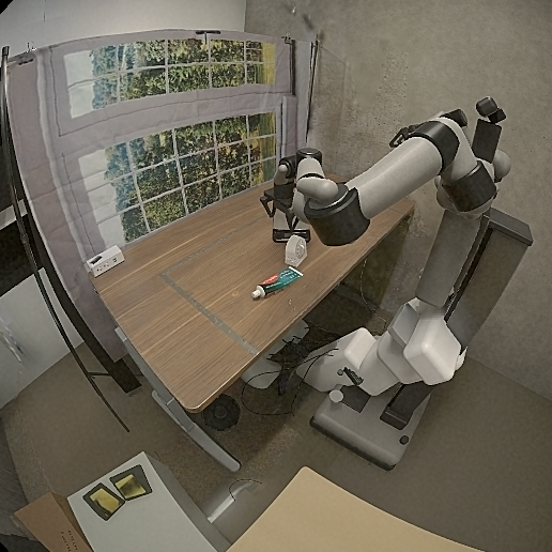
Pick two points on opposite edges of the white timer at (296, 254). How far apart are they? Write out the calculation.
True span ≈ 10.5 cm
Opposite edges: (296, 235), (296, 267)
Apparent span = 267 - 235 = 32 px
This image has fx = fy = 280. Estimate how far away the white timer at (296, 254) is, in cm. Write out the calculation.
Depth = focal length · true span / apparent span = 280 · 10.5 / 32 = 91.9 cm
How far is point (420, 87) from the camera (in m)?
1.114
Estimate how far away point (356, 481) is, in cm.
108.4
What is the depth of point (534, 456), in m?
1.056
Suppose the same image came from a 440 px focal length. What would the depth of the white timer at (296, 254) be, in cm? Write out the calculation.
Depth = focal length · true span / apparent span = 440 · 10.5 / 32 = 144.4 cm
